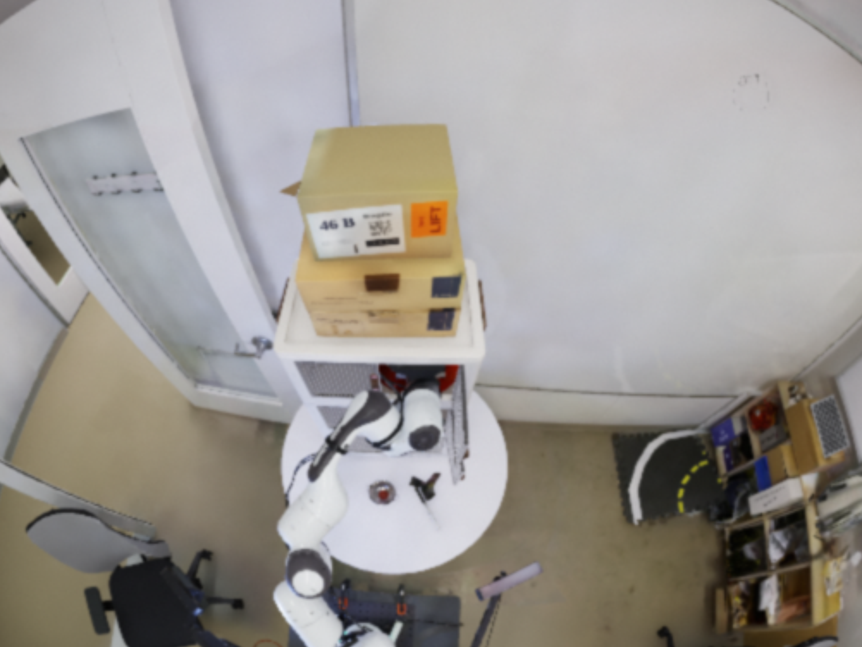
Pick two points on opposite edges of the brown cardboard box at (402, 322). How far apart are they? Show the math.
Physical size: about 31.6 cm
Endpoints: (313, 326), (459, 321)
Size in the image = sqrt((459 - 313)^2 + (326 - 321)^2) = 146 px
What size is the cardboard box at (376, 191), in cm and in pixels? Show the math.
Physical size: about 26.6 cm
Endpoints: (290, 195), (457, 189)
Size in the image = sqrt((457 - 290)^2 + (195 - 189)^2) = 167 px
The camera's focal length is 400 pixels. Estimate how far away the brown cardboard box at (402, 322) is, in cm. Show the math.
Depth = focal length * physical size / size in the image = 400 * 31.6 / 146 = 86.6 cm
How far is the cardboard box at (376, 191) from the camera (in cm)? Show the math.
Depth = focal length * physical size / size in the image = 400 * 26.6 / 167 = 63.7 cm
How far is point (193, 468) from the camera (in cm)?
207.4
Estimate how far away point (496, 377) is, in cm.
182.0
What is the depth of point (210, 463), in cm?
210.7
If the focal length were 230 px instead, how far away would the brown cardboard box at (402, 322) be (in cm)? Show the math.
Depth = focal length * physical size / size in the image = 230 * 31.6 / 146 = 49.8 cm
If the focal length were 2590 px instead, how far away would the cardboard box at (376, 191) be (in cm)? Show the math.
Depth = focal length * physical size / size in the image = 2590 * 26.6 / 167 = 412.5 cm
